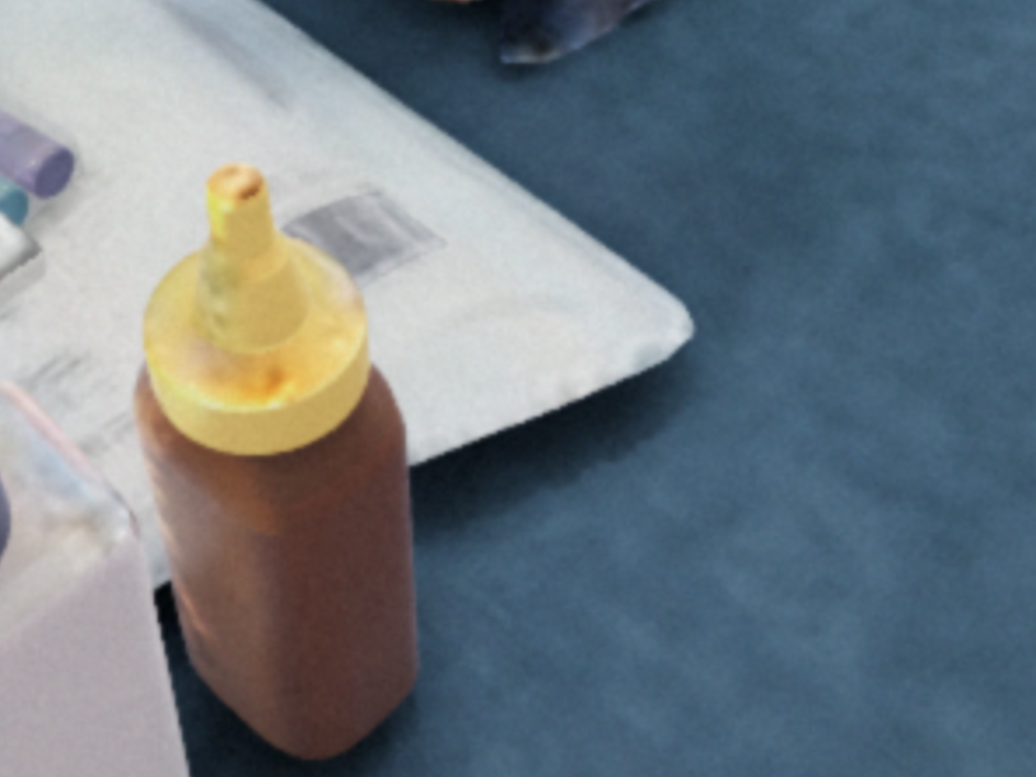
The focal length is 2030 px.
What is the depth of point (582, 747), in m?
0.447
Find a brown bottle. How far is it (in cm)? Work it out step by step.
Pixel: (257, 600)
Opposite edges: (168, 561), (412, 548)
Size in pixels = √((412 − 168)² + (561 − 548)²) = 244 px
True size ≈ 5.0 cm
Distance from the camera = focal length × true size / size in pixels = 2030 × 5.0 / 244 = 41.6 cm
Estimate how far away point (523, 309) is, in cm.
48.9
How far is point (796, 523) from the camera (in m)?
0.488
